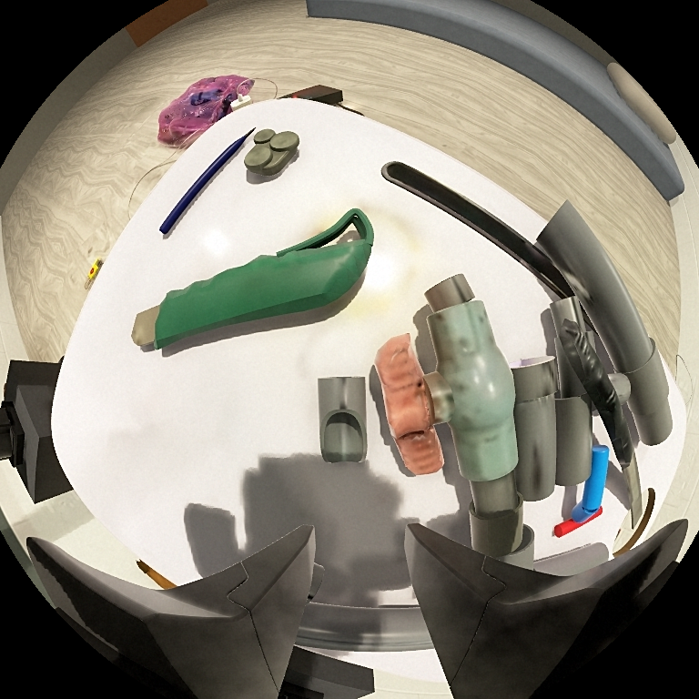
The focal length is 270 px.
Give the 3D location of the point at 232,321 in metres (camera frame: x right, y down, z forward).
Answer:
(-0.061, -0.015, 0.132)

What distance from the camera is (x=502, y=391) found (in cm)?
10.3

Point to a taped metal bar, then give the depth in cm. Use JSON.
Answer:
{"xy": [608, 398], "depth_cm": 9.8}

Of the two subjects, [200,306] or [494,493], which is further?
[200,306]

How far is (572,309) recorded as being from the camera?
0.12 metres

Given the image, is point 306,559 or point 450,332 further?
point 450,332

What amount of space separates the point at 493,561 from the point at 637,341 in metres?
0.17

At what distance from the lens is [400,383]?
0.383ft

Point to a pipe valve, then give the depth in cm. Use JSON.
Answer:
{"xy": [465, 382], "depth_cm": 10.7}

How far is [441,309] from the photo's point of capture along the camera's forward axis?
11.5 cm

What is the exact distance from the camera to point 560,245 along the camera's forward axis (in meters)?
0.12

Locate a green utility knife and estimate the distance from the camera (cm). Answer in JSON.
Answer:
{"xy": [311, 268], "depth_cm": 12.7}

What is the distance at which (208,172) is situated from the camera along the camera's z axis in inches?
5.82

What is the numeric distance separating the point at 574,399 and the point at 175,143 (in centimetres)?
83.5

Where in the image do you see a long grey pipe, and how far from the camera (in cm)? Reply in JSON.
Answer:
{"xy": [634, 357], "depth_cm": 10.8}

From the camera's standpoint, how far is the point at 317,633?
0.10 metres

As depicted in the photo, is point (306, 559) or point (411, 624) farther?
point (411, 624)

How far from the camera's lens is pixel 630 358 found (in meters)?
0.11

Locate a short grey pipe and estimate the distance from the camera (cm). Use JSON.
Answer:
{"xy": [339, 415], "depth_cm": 13.9}

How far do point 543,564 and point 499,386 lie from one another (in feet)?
0.53

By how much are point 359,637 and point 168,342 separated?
0.702ft

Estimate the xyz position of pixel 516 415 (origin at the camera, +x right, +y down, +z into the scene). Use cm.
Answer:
(8.8, 3.5, 12.2)
